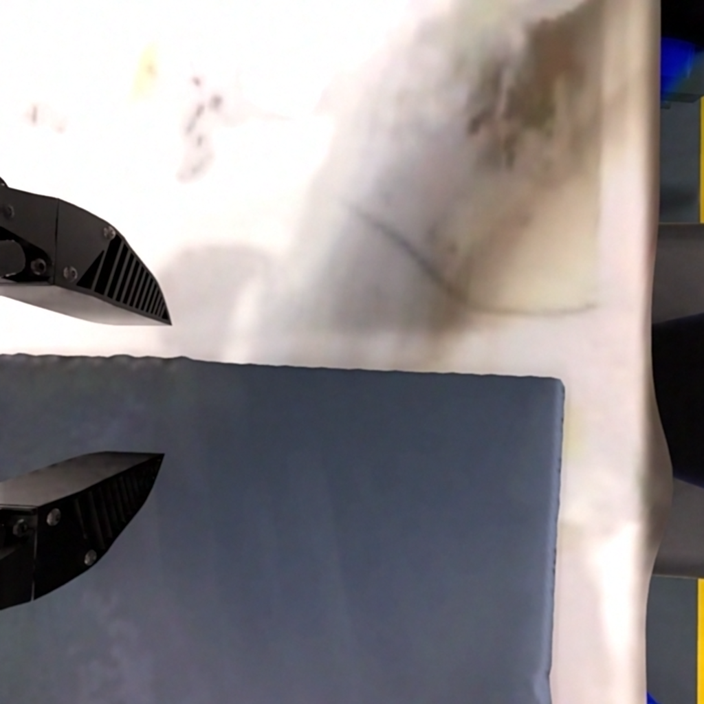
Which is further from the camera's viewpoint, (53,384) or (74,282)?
(53,384)

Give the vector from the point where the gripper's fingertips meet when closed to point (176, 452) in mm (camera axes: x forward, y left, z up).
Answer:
(1, -14, -25)

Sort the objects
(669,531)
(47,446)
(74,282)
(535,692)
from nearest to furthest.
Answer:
(74,282) → (535,692) → (47,446) → (669,531)

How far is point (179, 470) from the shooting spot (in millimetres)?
178

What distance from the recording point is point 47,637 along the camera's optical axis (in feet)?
0.588

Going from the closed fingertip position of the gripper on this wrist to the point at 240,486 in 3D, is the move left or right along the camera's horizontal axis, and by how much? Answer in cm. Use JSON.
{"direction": "right", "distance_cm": 3.9}

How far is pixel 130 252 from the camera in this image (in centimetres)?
14.7

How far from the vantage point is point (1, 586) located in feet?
0.331

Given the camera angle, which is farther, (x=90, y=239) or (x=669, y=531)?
(x=669, y=531)

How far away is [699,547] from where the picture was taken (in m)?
0.582

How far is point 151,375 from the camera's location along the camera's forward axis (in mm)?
181

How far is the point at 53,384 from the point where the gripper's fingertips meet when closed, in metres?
0.038

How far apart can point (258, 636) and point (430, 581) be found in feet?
0.217

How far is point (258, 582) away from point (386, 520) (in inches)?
2.08

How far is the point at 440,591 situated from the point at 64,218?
165 mm

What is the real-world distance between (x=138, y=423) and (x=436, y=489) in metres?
0.116

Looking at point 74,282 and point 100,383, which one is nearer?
point 74,282

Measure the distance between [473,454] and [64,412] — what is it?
158 millimetres

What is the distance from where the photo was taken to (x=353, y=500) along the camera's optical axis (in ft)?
0.561

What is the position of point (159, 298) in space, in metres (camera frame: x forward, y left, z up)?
(0.165, 0.068, 0.019)

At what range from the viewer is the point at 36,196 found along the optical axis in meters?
0.108

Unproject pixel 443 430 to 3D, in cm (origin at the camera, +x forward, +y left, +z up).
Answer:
(16.9, -3.3, -2.8)

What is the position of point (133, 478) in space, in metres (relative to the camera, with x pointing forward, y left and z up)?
(0.153, 0.071, -0.041)

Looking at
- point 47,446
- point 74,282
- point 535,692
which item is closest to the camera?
point 74,282

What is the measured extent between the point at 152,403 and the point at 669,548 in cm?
66.4

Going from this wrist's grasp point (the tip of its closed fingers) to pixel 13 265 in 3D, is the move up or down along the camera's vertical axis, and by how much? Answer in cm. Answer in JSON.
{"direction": "up", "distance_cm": 3.3}

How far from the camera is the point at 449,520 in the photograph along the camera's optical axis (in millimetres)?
167
